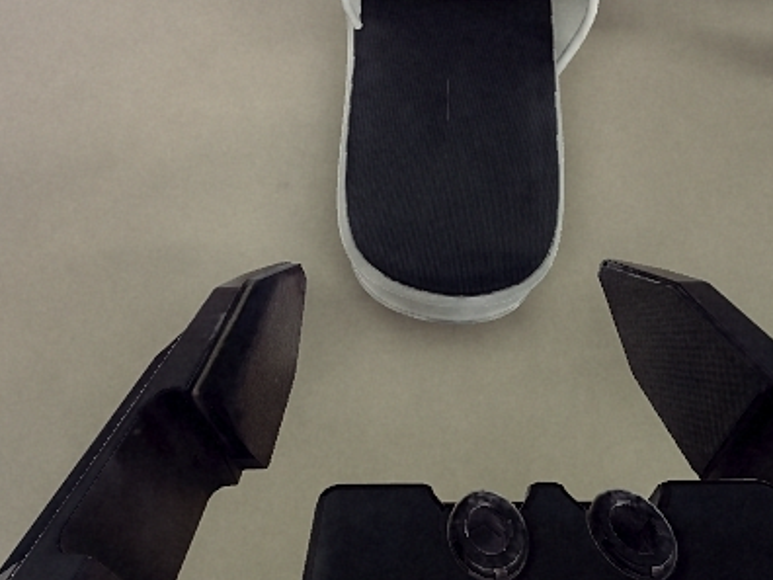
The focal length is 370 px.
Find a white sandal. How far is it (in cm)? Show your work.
Position in the image: (434, 127)
Endpoints: (343, 117), (561, 117)
Size in the image = 561 - 343 = 218 px
True size ~ 8.1 cm
Depth = focal length * true size / size in the image = 370 * 8.1 / 218 = 13.7 cm
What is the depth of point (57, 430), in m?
0.13
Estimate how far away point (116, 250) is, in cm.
15.2
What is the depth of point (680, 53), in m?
0.18
